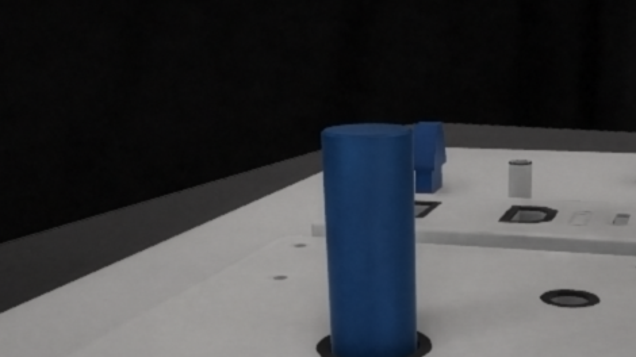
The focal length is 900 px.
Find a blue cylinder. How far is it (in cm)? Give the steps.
Location: (356, 246)
Edge pixels: (326, 243), (415, 241)
Size in the image = sqrt((415 - 326)**2 + (243 - 241)**2) = 89 px
True size ~ 1.6 cm
Depth = focal length * true size / size in the image = 900 * 1.6 / 89 = 16.2 cm
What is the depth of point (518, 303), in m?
0.193
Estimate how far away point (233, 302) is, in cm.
19.6
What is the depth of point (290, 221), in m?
0.310
